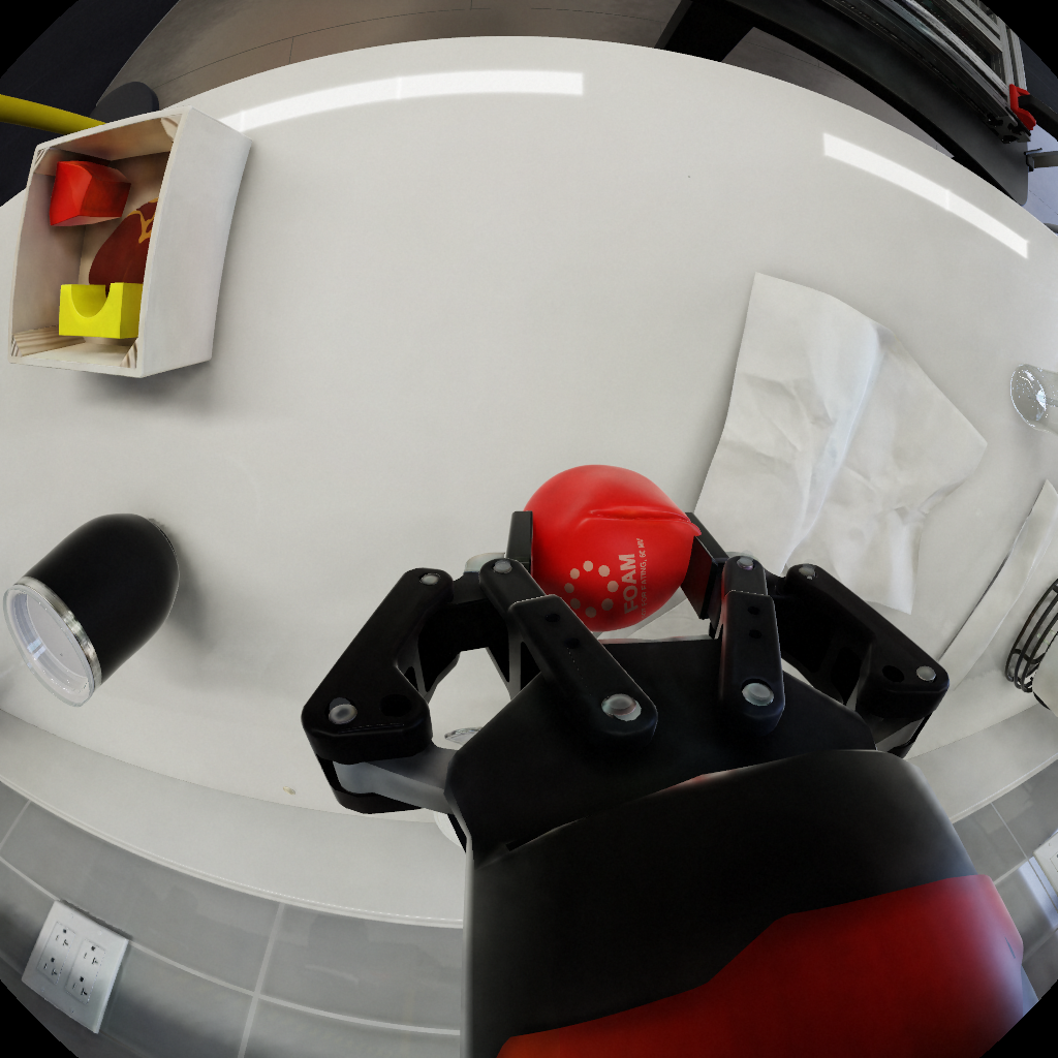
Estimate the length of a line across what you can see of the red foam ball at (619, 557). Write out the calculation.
Real size ≈ 5.9 cm
Opposite edges: (544, 482), (665, 603)
Apparent size = √((665 - 544)² + (603 - 482)²) = 171 px
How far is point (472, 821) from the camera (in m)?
0.062
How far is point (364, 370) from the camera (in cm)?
22.9
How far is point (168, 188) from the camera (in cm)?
13.0
